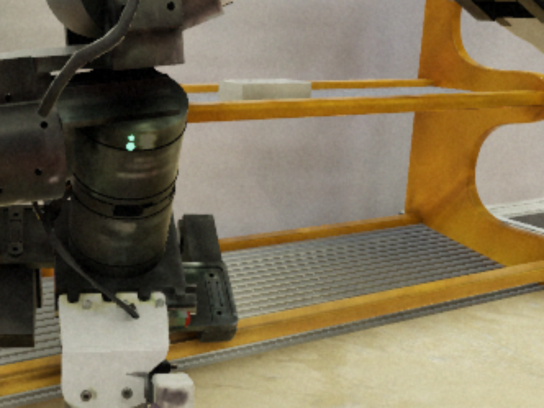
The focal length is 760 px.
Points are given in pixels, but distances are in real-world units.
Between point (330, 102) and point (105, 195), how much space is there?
0.198 meters

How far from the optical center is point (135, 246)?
40.8 centimetres

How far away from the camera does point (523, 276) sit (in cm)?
60.3

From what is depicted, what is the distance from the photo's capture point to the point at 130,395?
0.371 metres

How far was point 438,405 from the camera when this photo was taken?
445 millimetres

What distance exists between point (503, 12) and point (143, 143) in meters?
0.280

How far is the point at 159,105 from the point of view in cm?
36.8

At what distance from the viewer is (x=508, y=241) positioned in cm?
68.3

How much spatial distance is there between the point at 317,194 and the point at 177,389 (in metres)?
0.470

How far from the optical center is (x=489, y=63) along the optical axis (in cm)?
91.4

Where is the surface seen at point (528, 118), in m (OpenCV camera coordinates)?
(0.213, -0.070, 0.656)

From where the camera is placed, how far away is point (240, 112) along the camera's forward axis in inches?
19.08

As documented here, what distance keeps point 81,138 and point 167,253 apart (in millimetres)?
103

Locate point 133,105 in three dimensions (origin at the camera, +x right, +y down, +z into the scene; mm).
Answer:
(-67, -47, 364)

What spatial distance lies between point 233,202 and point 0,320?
1.199ft

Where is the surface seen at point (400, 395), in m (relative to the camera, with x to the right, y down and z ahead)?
(0.077, 0.115, 0.454)

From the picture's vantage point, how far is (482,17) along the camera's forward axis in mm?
522
